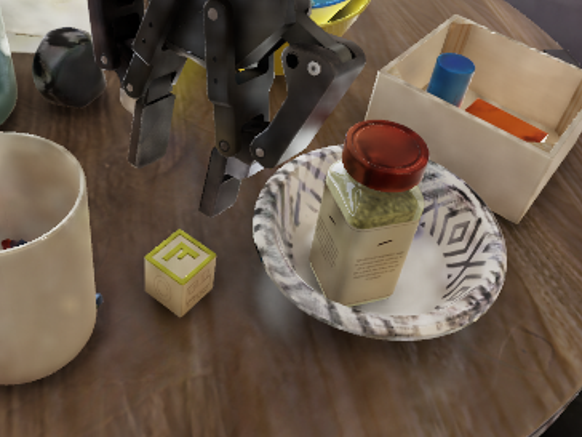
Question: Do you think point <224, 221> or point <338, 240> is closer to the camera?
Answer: Point <338, 240>.

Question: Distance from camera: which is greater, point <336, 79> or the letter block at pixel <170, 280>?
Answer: The letter block at pixel <170, 280>.

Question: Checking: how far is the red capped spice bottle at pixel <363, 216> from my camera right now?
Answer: 339 mm.

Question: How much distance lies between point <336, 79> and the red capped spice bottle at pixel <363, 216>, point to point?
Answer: 109 mm.

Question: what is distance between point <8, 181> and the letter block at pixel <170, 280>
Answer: 99 mm.

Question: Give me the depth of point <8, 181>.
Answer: 335 mm.

